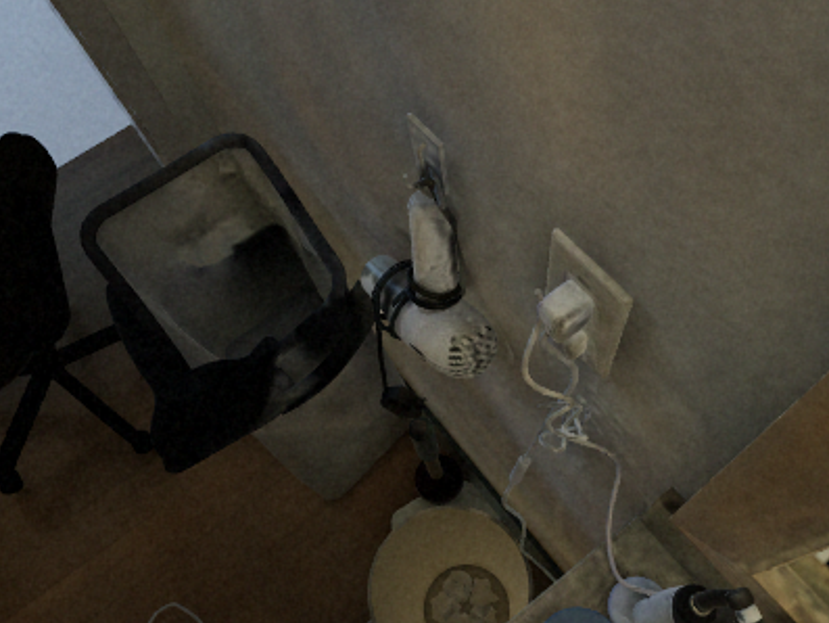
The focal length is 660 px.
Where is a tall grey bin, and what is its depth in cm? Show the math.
Pixel: (220, 254)
Edge pixels: (185, 154), (299, 480)
Size in pixels = sqrt((299 - 185)^2 + (480 - 154)^2) = 345 px
Physical size ≈ 62.7 cm
Depth = focal length * physical size / size in pixels = 660 * 62.7 / 345 = 119.9 cm
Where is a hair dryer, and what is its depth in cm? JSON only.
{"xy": [433, 293], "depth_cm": 62.2}
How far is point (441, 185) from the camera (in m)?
0.518
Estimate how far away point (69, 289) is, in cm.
186.2
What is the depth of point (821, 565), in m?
0.395
